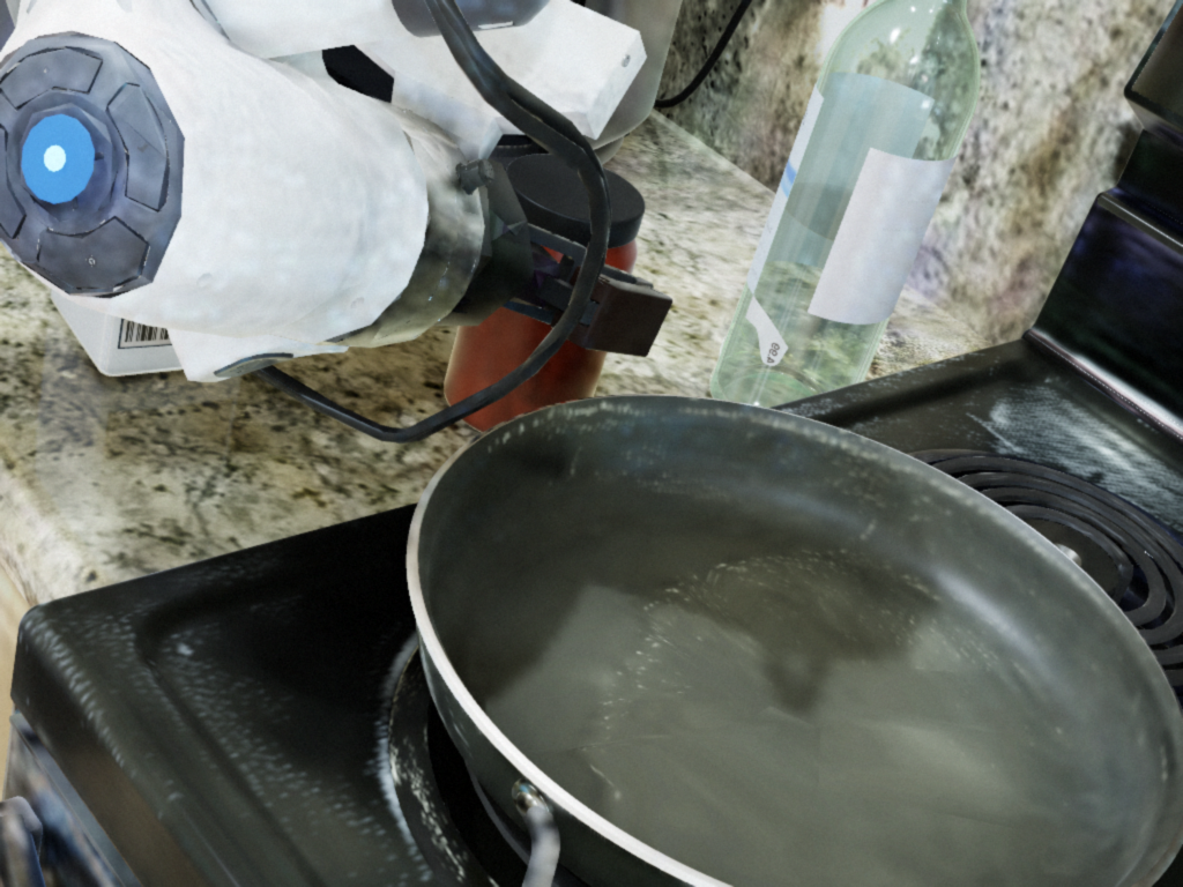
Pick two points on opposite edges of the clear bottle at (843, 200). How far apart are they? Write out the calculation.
Actual span: about 7.4 cm
Edges: (782, 178), (926, 230)
Span in pixels = sqrt((926 - 782)^2 + (230 - 178)^2) = 153 px
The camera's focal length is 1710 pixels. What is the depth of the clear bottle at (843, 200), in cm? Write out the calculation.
Depth = focal length * actual span / span in pixels = 1710 * 7.4 / 153 = 82.7 cm
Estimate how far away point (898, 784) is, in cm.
58.4
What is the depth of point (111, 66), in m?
0.453
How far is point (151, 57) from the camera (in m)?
0.456
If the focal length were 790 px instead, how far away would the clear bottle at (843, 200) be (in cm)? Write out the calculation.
Depth = focal length * actual span / span in pixels = 790 * 7.4 / 153 = 38.2 cm
